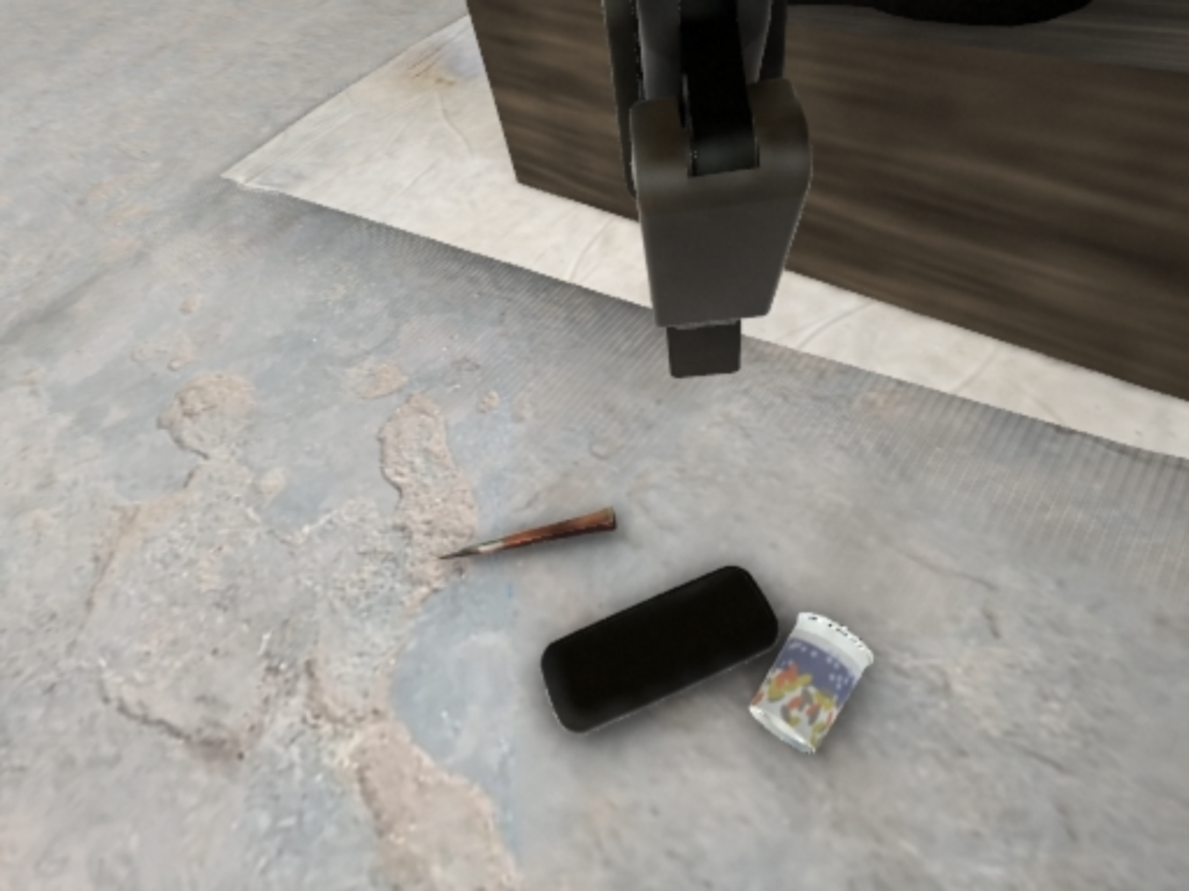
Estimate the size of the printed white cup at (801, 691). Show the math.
Real span ~ 5.8 cm
Opposite edges: (775, 733), (843, 626)
Span in pixels = sqrt((843 - 775)**2 + (733 - 626)**2) = 127 px
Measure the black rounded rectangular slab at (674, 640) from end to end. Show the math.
Real span ~ 11.3 cm
Opposite edges: (548, 697), (766, 600)
Span in pixels = sqrt((766 - 548)**2 + (697 - 600)**2) = 239 px
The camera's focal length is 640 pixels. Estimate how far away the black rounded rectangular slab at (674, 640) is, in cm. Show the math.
Depth = focal length * real span / span in pixels = 640 * 11.3 / 239 = 30.3 cm
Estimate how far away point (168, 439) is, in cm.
46.8
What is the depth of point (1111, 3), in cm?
30.2
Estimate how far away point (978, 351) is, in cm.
39.3
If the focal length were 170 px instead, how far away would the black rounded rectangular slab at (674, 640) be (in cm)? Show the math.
Depth = focal length * real span / span in pixels = 170 * 11.3 / 239 = 8.0 cm
